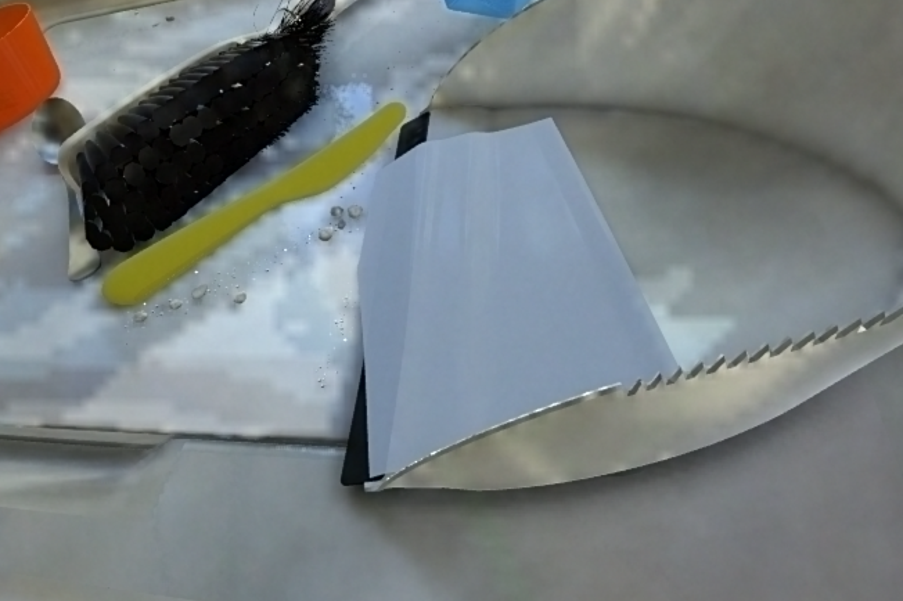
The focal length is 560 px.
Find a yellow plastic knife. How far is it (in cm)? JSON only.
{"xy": [125, 280], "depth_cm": 26.0}
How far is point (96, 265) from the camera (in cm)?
27.9
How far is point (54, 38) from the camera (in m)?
0.526
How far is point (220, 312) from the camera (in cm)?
24.4
